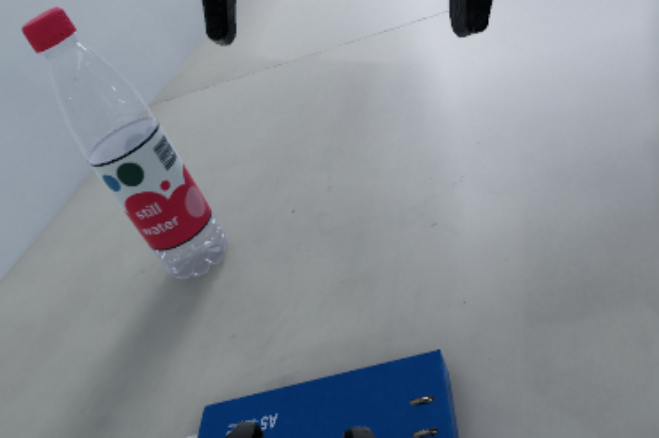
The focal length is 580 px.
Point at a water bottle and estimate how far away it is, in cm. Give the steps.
Location: (176, 211)
Opposite edges: (58, 44), (208, 269)
Span in pixels = √((208 − 58)² + (269 − 44)²) = 270 px
Actual span ≈ 20.3 cm
Depth = focal length × actual span / span in pixels = 580 × 20.3 / 270 = 43.6 cm
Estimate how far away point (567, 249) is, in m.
0.359
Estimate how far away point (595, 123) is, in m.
0.438
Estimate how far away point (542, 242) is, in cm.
37.2
